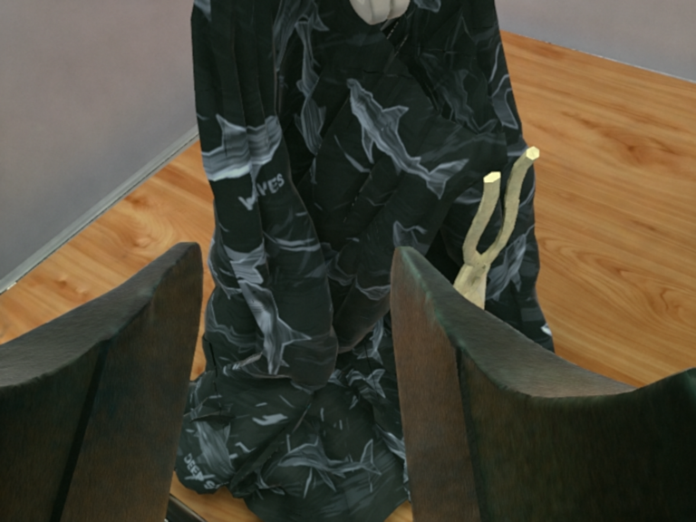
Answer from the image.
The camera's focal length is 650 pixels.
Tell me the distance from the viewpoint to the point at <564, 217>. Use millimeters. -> 633 mm
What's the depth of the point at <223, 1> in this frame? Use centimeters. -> 27.2 cm
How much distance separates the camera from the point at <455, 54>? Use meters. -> 0.304 m
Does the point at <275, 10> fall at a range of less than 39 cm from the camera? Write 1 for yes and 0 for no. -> 1
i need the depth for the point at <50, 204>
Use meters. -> 0.686 m
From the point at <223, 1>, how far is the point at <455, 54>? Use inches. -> 4.3 in
